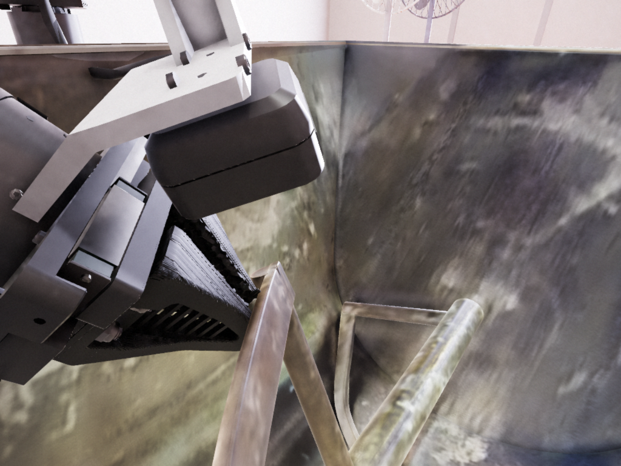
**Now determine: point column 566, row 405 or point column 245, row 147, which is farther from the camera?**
point column 566, row 405

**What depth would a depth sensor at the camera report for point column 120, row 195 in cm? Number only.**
11.0

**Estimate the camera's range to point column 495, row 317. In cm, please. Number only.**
37.0

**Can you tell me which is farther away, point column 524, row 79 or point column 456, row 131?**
point column 456, row 131

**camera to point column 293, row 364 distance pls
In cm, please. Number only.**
20.0

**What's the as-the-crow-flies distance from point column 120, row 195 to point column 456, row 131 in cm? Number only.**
30.2

